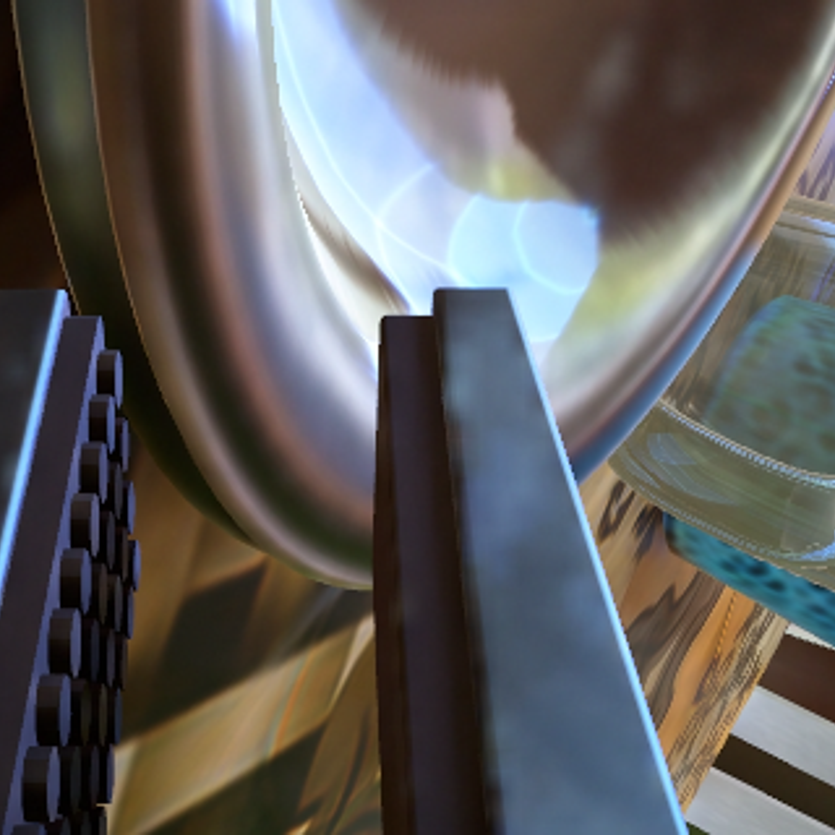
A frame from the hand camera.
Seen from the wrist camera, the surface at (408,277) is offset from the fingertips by 1.5 centimeters right.
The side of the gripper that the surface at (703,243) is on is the right.
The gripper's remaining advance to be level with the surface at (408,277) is 9.5 centimeters.
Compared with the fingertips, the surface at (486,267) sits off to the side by 2.7 centimeters right.
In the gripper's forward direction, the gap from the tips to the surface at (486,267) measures 11.1 centimeters.
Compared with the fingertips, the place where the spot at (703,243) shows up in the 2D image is higher.
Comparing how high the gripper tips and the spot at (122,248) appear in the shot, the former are lower.
